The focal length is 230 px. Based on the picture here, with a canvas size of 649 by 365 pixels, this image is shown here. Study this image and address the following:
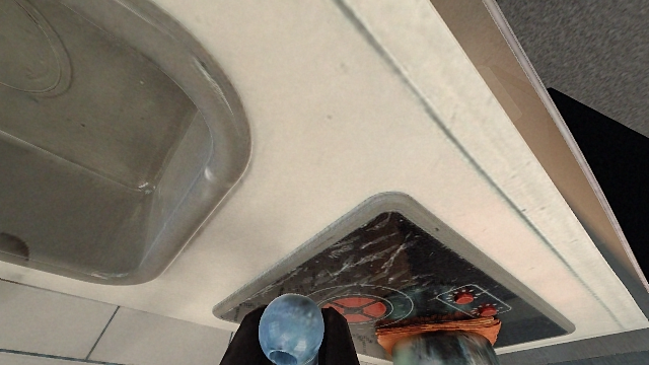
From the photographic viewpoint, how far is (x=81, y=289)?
0.173m

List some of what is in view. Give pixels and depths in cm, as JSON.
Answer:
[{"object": "orange towel", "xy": [491, 325], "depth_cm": 19.0}, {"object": "blue handled utensil", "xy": [296, 330], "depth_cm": 7.5}]

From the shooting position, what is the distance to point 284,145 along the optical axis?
8.8 cm

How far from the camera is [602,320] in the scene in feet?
0.689

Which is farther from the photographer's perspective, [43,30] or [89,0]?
[43,30]

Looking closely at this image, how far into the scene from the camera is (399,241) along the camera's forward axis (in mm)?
122

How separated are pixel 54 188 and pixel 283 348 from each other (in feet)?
0.645

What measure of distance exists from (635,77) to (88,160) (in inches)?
48.14

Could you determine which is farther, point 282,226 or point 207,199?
point 282,226

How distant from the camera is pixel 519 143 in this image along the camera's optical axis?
87 millimetres

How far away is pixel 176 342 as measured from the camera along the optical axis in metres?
0.204

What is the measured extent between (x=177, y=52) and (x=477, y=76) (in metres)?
0.085

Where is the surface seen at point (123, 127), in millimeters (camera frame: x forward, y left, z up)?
(154, 132, 36)

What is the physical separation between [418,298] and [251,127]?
0.539ft

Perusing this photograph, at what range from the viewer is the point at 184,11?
6.1 centimetres

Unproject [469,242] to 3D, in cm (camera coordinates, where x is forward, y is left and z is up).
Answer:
(12.8, -7.9, -3.3)

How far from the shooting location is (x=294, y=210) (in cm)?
11.2

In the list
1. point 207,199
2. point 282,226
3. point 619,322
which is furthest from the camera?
point 619,322
